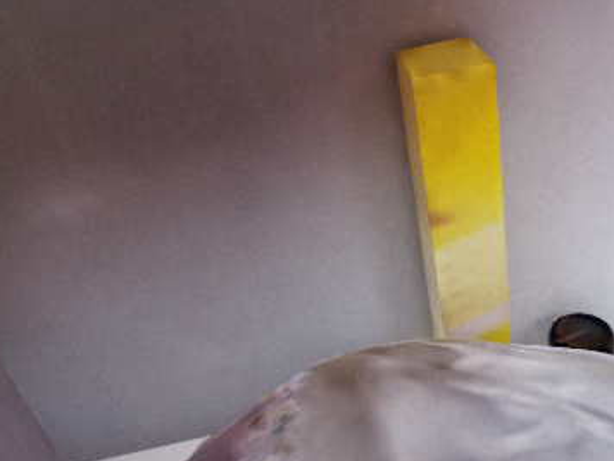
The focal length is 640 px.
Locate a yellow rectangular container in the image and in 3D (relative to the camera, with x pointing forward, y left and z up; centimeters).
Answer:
(440, 85), at (27.1, -5.7, 6.2)

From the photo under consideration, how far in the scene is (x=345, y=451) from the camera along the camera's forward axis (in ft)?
0.803

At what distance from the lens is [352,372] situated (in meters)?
0.287

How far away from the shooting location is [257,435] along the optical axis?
268 mm

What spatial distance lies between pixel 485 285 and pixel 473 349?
0.123 feet

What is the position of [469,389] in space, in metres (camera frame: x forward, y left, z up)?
(0.273, -0.070, -0.068)

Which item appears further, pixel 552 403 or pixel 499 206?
pixel 499 206

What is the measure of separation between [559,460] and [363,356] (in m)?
0.096

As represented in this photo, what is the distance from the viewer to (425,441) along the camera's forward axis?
246mm

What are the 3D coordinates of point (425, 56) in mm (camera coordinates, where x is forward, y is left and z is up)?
(291, -54, 80)

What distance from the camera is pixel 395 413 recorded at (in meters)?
0.260

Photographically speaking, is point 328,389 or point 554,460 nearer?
point 554,460

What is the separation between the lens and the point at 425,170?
0.291 metres

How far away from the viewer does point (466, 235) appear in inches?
12.24

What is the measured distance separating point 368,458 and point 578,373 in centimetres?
11.7

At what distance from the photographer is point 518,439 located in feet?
0.811

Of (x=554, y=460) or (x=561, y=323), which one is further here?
(x=561, y=323)

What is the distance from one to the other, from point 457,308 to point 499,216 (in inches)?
2.23
